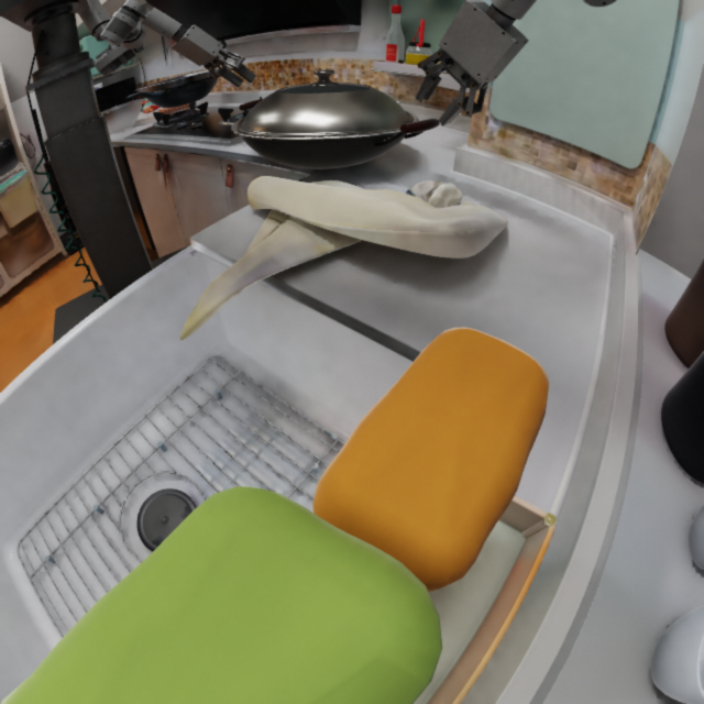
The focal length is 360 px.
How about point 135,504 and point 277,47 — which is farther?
point 277,47

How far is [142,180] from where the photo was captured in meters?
1.24

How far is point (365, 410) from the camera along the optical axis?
0.50 metres

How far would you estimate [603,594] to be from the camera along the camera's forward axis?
13.6 centimetres

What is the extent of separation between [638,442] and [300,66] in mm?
1564

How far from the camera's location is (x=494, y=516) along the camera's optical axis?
0.209ft

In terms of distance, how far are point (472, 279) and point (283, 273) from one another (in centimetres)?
23.8

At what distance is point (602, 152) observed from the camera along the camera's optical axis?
0.47m

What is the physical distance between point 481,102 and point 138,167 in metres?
1.40

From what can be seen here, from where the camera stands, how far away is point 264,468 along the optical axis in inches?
20.48

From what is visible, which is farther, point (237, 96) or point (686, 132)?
point (237, 96)

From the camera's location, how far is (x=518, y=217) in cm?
56.1

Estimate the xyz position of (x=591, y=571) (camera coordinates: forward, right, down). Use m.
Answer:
(0.157, 0.147, 0.134)

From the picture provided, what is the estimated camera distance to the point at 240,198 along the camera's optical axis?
93.6cm

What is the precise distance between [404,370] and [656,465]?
10.73 inches

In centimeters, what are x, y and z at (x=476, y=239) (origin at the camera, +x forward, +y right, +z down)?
(37.5, 14.0, -12.7)

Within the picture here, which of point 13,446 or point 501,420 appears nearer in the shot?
point 501,420
